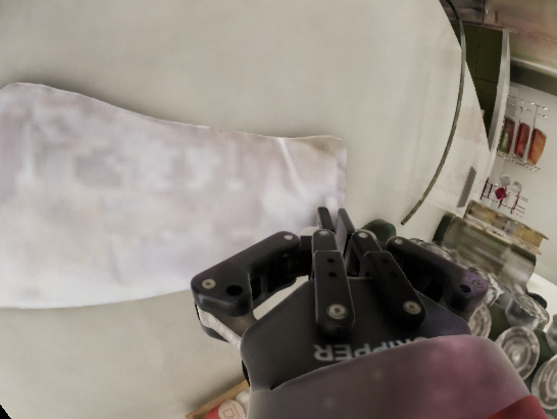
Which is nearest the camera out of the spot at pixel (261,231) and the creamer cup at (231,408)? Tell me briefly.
The spot at pixel (261,231) is closer to the camera.

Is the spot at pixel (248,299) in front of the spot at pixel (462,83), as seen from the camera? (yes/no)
yes

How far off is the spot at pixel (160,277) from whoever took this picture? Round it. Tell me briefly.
0.13 metres.

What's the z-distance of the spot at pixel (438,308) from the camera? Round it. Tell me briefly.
Roughly 0.07 metres from the viewpoint.

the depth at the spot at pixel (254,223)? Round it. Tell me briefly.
That's 0.15 metres.

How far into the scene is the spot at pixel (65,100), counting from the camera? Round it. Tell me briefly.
The camera is 0.06 metres from the spot at pixel (65,100).

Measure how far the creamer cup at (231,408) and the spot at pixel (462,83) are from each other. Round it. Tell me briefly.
The distance is about 0.50 metres.

